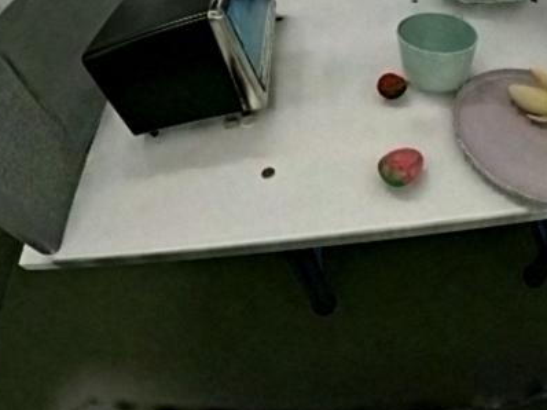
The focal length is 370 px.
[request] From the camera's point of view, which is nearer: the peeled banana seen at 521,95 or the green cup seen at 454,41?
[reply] The peeled banana
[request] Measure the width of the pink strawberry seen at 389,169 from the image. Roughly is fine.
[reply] 0.06 metres
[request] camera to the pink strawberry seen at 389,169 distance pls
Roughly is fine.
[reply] 0.44 metres
